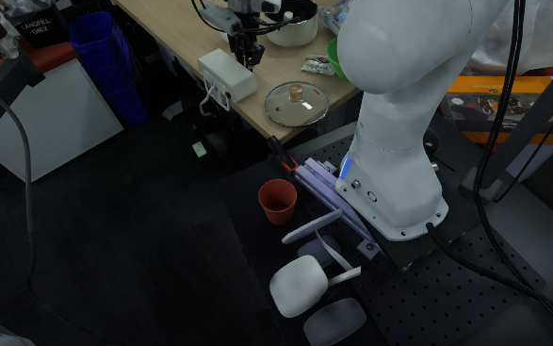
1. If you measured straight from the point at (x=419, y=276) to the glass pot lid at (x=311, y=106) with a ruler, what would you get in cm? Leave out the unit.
45.4
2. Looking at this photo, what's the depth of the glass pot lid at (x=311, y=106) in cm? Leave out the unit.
80.9
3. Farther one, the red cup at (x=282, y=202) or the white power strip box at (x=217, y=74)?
white power strip box
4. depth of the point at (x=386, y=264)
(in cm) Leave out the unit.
60.9
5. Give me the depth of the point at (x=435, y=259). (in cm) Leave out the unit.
60.8
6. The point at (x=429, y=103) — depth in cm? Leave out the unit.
45.4
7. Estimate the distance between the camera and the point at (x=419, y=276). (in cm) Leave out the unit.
59.3
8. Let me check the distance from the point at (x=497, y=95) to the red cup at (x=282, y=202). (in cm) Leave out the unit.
82.0
